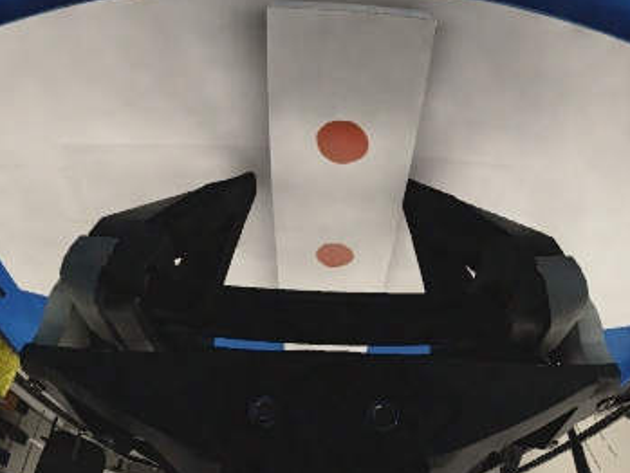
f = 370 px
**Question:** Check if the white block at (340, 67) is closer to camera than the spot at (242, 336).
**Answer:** No.

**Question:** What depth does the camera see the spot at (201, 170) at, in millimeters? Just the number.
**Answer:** 166

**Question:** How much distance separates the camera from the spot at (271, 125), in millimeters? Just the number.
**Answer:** 130

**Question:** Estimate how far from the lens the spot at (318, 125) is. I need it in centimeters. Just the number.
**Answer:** 12.9

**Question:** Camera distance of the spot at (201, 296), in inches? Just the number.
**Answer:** 3.6

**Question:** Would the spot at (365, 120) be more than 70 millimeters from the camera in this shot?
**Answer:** Yes.

